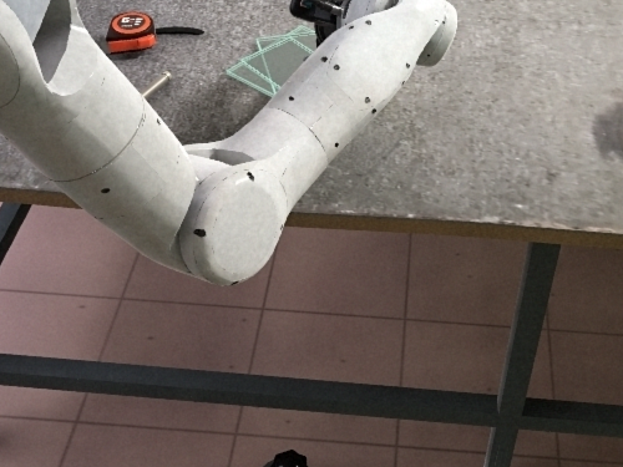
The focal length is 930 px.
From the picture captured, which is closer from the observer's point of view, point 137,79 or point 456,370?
point 137,79

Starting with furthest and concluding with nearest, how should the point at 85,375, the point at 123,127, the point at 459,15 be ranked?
the point at 85,375
the point at 459,15
the point at 123,127

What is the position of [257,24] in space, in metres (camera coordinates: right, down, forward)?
(-0.078, -0.304, 1.345)

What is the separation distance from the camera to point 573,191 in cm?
108.5

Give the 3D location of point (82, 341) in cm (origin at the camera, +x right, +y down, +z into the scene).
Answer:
(-45.5, 21.5, 193.2)

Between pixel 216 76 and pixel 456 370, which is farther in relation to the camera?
pixel 456 370

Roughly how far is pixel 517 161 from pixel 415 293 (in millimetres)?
902

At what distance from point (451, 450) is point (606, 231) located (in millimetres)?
806

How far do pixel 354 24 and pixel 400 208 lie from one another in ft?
0.86

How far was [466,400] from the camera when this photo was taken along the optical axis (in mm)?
1516

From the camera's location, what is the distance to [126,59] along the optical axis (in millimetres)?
1286

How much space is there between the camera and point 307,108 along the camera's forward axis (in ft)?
2.78

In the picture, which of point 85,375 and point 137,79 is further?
point 85,375

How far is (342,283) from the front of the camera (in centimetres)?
202.5

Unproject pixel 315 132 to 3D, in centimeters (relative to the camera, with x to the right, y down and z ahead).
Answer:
(0.4, -9.2, 84.4)

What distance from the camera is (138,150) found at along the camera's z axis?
0.69 metres

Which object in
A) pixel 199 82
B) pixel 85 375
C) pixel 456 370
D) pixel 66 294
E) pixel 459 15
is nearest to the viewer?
pixel 199 82

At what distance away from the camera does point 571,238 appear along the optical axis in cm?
105.1

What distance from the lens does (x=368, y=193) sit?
108.9cm

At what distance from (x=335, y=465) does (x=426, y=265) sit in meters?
0.53

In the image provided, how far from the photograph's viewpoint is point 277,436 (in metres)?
1.77

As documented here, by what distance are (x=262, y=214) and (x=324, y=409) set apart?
0.81 meters

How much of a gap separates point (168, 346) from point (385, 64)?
3.828 feet
